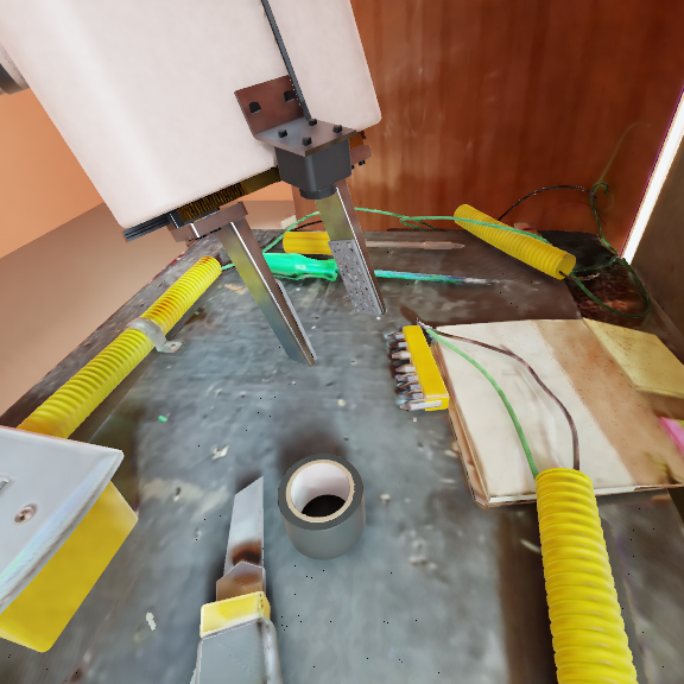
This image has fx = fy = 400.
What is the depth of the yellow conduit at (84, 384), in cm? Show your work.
True size ≈ 2.4 cm
Edges: (75, 374), (100, 402)
Apparent size = √((100 − 75)² + (402 − 374)²) = 38 px
Distance = focal length × true size ÷ apparent size = 400 × 2.4 ÷ 38 = 25.3 cm
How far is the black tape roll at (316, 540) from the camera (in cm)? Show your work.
True size ≈ 3.8 cm
Edges: (280, 510), (364, 503)
Apparent size = √((364 − 280)² + (510 − 503)²) = 84 px
Distance = focal length × true size ÷ apparent size = 400 × 3.8 ÷ 84 = 18.1 cm
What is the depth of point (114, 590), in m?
0.184
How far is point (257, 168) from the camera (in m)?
0.176
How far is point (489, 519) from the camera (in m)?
0.198
